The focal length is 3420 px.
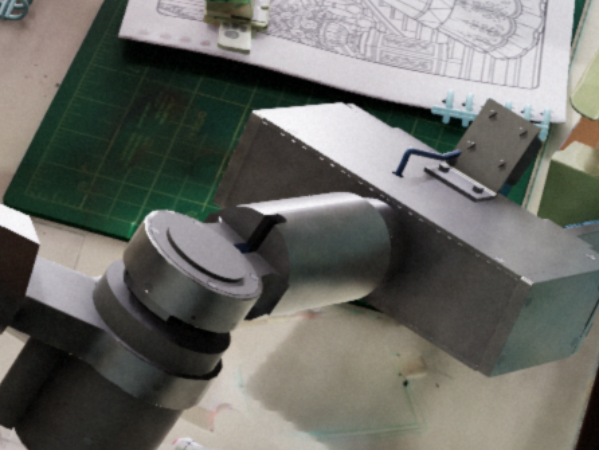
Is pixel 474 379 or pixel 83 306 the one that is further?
pixel 474 379

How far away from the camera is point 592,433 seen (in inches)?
39.56

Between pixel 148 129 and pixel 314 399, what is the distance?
181 mm

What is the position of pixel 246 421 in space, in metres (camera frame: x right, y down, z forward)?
(-0.022, 0.082, 1.436)

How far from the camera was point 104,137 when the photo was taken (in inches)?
61.37

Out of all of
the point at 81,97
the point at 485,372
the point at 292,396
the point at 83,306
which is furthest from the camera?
the point at 81,97

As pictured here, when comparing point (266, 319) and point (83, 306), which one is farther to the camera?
point (266, 319)

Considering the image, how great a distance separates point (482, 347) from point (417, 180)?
87mm

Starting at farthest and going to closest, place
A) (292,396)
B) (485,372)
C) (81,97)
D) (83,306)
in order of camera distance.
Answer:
1. (81,97)
2. (292,396)
3. (485,372)
4. (83,306)

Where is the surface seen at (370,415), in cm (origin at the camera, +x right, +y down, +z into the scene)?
(3.0, 8.1, 145.0)

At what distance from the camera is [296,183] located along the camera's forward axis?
1.394 meters

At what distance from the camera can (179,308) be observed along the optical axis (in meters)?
1.241

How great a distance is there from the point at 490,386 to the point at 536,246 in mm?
104

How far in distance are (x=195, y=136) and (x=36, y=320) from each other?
34.0cm

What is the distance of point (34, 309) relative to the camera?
123.8 centimetres

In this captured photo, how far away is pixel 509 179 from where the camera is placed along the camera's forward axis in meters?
1.436

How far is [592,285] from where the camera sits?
1.400m

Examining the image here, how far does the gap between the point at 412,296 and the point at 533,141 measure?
10.4cm

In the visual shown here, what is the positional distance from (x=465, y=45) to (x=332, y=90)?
0.255 ft

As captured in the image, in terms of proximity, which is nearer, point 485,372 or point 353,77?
point 485,372

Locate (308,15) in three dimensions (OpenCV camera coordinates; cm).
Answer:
(0.4, -10.1, 164.5)

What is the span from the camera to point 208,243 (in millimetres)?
1264

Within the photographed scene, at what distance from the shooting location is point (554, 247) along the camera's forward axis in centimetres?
140.0
